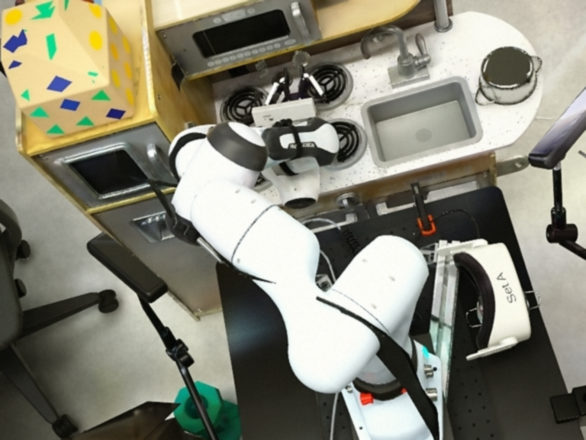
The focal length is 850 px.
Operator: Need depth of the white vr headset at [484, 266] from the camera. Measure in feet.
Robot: 4.8
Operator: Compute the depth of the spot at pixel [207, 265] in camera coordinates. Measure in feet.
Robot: 7.2
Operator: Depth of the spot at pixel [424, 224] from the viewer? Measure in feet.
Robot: 5.5
